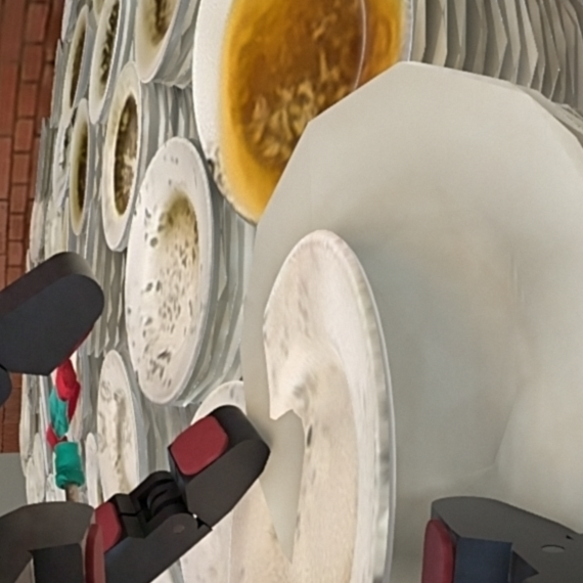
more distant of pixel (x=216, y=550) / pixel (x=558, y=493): Pixel (x=216, y=550).
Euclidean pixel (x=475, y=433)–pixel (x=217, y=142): 30.5 centimetres.
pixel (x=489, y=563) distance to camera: 15.1 centimetres.
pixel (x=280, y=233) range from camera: 32.1 centimetres.
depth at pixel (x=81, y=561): 14.6 centimetres.
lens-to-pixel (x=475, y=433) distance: 22.5 centimetres.
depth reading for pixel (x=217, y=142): 45.6 centimetres.
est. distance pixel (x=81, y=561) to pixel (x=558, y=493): 13.6 centimetres.
